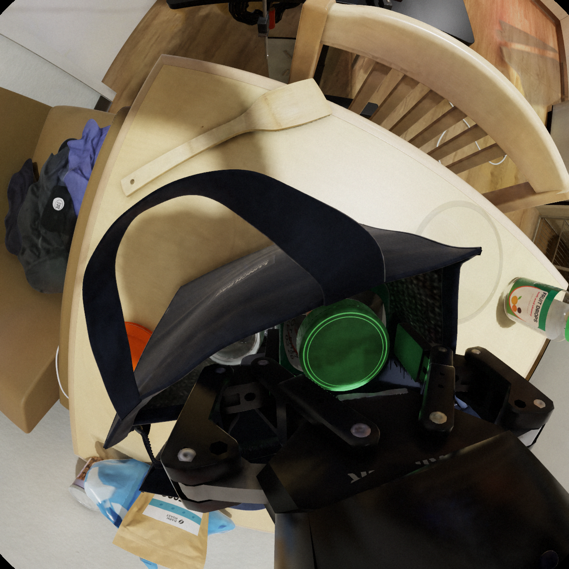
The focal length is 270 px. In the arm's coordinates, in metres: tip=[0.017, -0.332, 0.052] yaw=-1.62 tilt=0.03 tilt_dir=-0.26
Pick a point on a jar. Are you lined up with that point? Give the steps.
Jar: at (546, 309)
Going straight down, the gripper lands at: (312, 285)
Gap right in the image ≈ 0.347 m
Gap up in the image ≈ -0.029 m
Image right, in the arm's axes = (cos(yaw), sin(yaw)) = (cos(-1.62), sin(-1.62)) = (-0.049, -0.999)
Image up, in the arm's axes = (-sin(yaw), cos(yaw)) = (0.999, -0.049)
Move = gap right × image right + gap up × image up = 0.347 × (-0.049, -0.999) + (-0.029) × (0.999, -0.049) = (-0.046, -0.345) m
Target = tip + move = (0.017, -0.332) + (-0.046, -0.345) = (-0.029, -0.677) m
Distance to move = √((-0.046)² + (-0.345)²) = 0.348 m
Lined up (within 0.02 m)? 0.348 ≥ 0.02, so no
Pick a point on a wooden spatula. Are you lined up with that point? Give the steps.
Wooden spatula: at (280, 113)
Going straight down, the gripper lands at: (312, 285)
Gap right in the image ≈ -0.034 m
Gap up in the image ≈ 0.217 m
Image right, in the arm's axes = (cos(yaw), sin(yaw)) = (cos(-1.62), sin(-1.62)) = (-0.049, -0.999)
Image up, in the arm's axes = (-sin(yaw), cos(yaw)) = (0.999, -0.049)
Move = gap right × image right + gap up × image up = -0.034 × (-0.049, -0.999) + 0.217 × (0.999, -0.049) = (0.218, 0.023) m
Target = tip + move = (0.017, -0.332) + (0.218, 0.023) = (0.235, -0.309) m
Distance to move = √(0.218² + 0.023²) = 0.219 m
Lined up (within 0.02 m)? 0.219 ≥ 0.02, so no
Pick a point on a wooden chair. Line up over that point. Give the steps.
Wooden chair: at (490, 92)
Going straight down, the gripper lands at: (312, 285)
Gap right in the image ≈ 0.237 m
Gap up in the image ≈ 0.260 m
Image right, in the arm's axes = (cos(yaw), sin(yaw)) = (cos(-1.62), sin(-1.62)) = (-0.049, -0.999)
Image up, in the arm's axes = (-sin(yaw), cos(yaw)) = (0.999, -0.049)
Move = gap right × image right + gap up × image up = 0.237 × (-0.049, -0.999) + 0.260 × (0.999, -0.049) = (0.248, -0.250) m
Target = tip + move = (0.017, -0.332) + (0.248, -0.250) = (0.265, -0.582) m
Distance to move = √(0.248² + (-0.250)²) = 0.352 m
Already lined up (within 0.02 m)? 0.352 ≥ 0.02, so no
